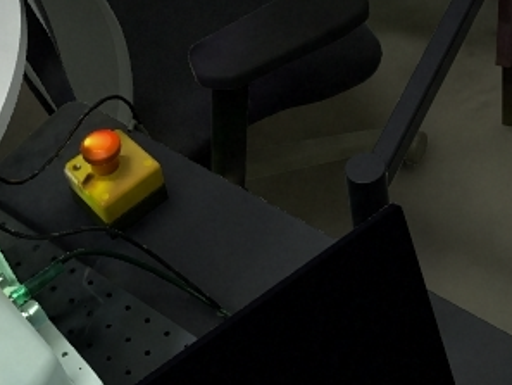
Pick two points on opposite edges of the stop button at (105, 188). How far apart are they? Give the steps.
True span: about 8.4 cm
Opposite edges: (84, 210), (144, 150)
Apparent span = sqrt((144 - 84)^2 + (210 - 150)^2) = 85 px
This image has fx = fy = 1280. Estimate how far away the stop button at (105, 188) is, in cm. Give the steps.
Depth = focal length * true span / apparent span = 1280 * 8.4 / 85 = 126.5 cm
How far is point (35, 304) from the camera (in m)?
1.073
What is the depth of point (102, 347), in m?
1.154
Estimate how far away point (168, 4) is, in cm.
190.5
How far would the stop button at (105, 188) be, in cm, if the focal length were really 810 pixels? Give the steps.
Depth = focal length * true span / apparent span = 810 * 8.4 / 85 = 80.0 cm
